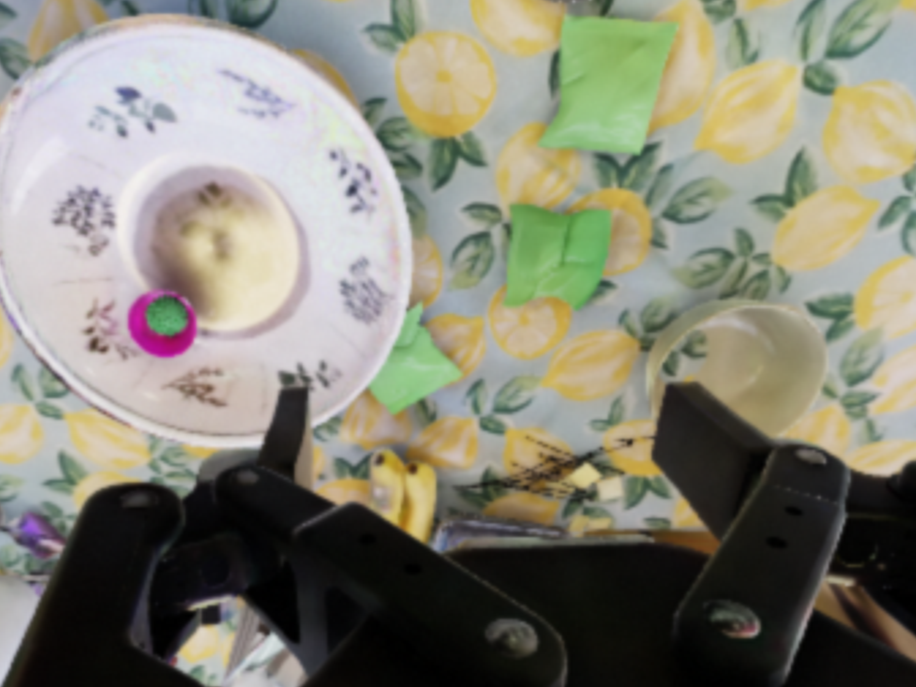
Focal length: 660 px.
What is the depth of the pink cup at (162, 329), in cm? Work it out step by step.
Actual size: about 6.1 cm
Edges: (162, 288), (162, 357)
Size in pixels = 357 - 288 = 69 px
Depth = focal length * actual size / size in pixels = 660 * 6.1 / 69 = 58.3 cm
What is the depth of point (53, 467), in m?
0.71
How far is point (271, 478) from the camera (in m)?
0.11
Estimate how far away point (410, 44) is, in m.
0.50
